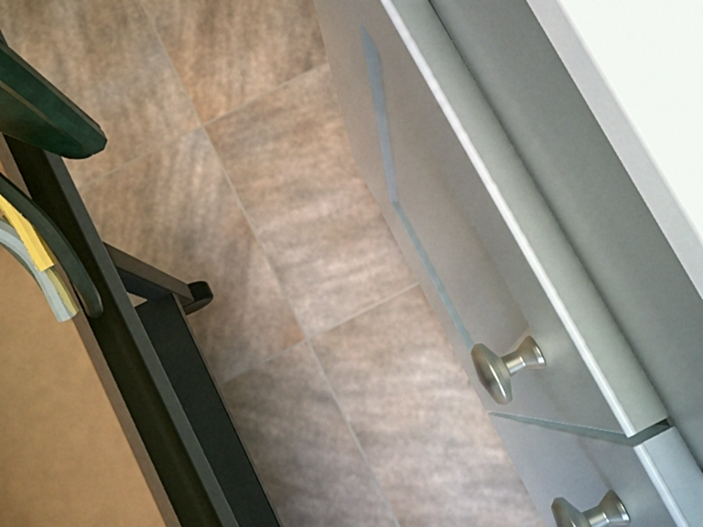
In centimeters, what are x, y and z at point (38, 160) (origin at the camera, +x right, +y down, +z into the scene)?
(-9.3, -3.1, 25.0)

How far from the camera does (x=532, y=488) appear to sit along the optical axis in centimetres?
77.8

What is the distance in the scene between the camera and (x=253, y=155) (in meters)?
1.057

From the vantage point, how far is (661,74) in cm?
16.3

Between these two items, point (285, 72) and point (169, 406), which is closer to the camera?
point (169, 406)

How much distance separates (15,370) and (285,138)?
85.1cm

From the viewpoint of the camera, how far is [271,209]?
41.12 inches

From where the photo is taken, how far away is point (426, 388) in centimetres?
99.5

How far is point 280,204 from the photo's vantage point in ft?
3.427

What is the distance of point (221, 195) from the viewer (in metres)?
1.052

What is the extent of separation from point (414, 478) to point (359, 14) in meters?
0.692

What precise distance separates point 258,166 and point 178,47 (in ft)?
0.640

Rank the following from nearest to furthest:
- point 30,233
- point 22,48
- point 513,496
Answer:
point 30,233 < point 513,496 < point 22,48

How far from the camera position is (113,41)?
1.096 meters

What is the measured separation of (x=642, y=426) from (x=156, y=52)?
0.938 metres

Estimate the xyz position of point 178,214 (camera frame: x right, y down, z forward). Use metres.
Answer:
(-0.218, -0.062, 1.052)

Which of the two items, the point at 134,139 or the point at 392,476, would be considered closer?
the point at 392,476
